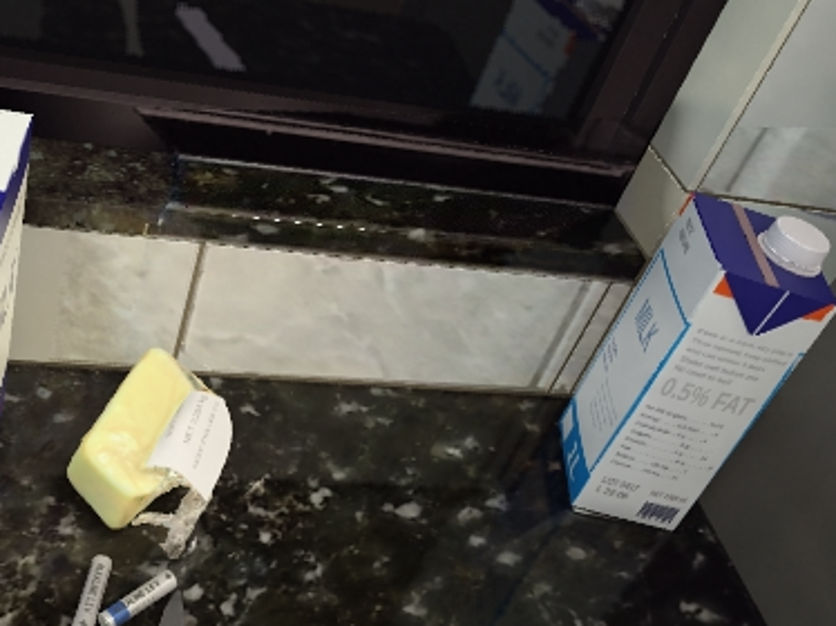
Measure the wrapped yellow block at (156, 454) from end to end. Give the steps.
Real size ≈ 9.5 cm
Edge pixels: (112, 529), (200, 381)
Size in the image = √((200 − 112)² + (529 − 381)²) = 172 px
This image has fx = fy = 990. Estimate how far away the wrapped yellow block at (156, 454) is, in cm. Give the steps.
Depth = focal length × real size ÷ size in the image = 990 × 9.5 ÷ 172 = 54.7 cm
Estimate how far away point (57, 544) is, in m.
0.53
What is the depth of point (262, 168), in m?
0.62
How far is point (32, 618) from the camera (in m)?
0.49
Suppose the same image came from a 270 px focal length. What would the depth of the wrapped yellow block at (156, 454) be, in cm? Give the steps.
Depth = focal length × real size ÷ size in the image = 270 × 9.5 ÷ 172 = 14.9 cm
